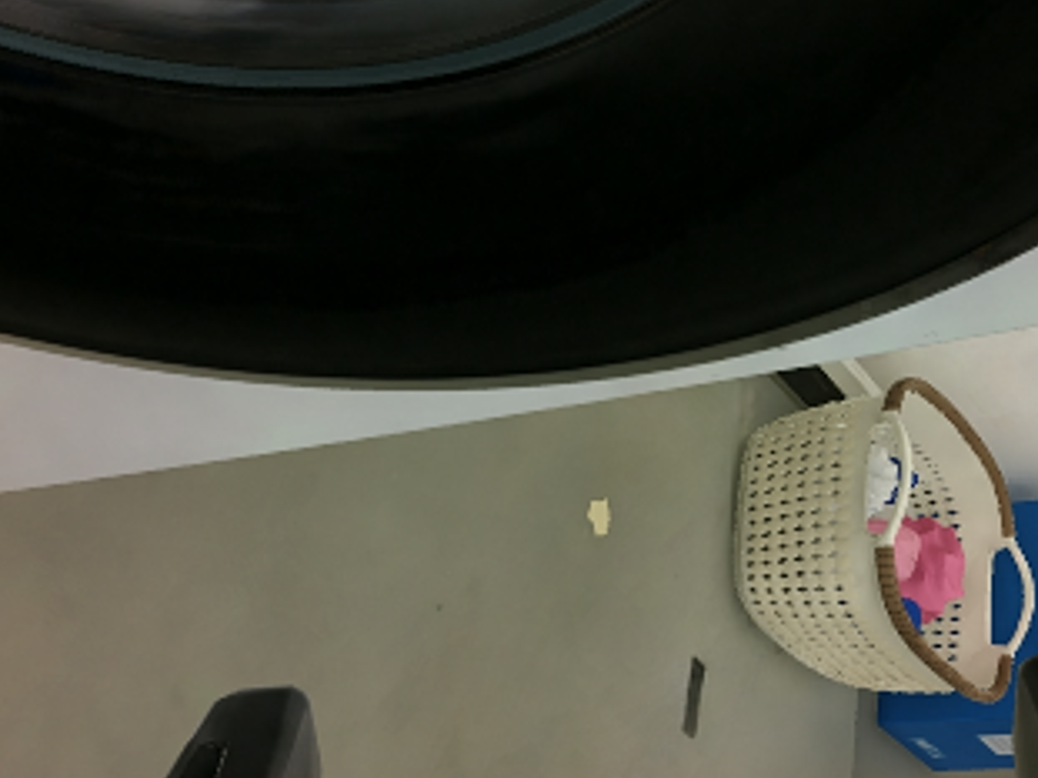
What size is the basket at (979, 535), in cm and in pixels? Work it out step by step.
Physical size ≈ 26.3 cm
Edge pixels: (836, 404), (913, 690)
Apparent size = √((913 − 836)² + (690 − 404)²) = 296 px
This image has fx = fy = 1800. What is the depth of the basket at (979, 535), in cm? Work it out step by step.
Distance = focal length × physical size / apparent size = 1800 × 26.3 / 296 = 159.9 cm
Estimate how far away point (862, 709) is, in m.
1.708
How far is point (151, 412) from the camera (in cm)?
58.3
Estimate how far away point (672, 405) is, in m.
1.462
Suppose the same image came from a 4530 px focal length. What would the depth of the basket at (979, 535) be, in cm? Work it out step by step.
Distance = focal length × physical size / apparent size = 4530 × 26.3 / 296 = 402.5 cm
